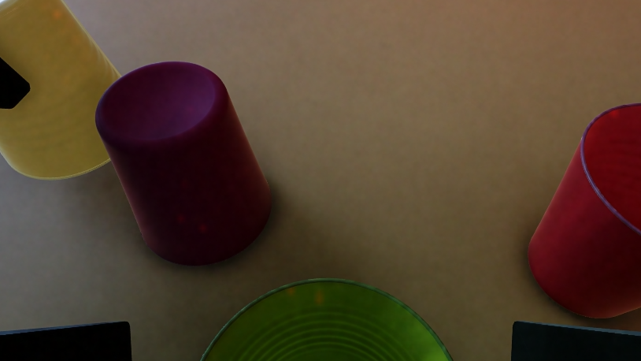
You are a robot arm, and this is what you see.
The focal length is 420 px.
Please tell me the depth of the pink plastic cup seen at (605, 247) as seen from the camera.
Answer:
approximately 6.3 inches
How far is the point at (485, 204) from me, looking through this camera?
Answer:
approximately 9.8 inches
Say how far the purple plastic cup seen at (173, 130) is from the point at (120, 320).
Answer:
approximately 4.2 inches
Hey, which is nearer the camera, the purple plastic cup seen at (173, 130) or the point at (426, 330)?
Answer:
the point at (426, 330)
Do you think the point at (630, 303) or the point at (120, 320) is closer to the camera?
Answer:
the point at (630, 303)
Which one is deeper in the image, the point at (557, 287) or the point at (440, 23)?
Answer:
the point at (440, 23)
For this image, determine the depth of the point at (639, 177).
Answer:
approximately 8.0 inches
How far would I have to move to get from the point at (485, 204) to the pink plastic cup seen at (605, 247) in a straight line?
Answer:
approximately 3.6 inches
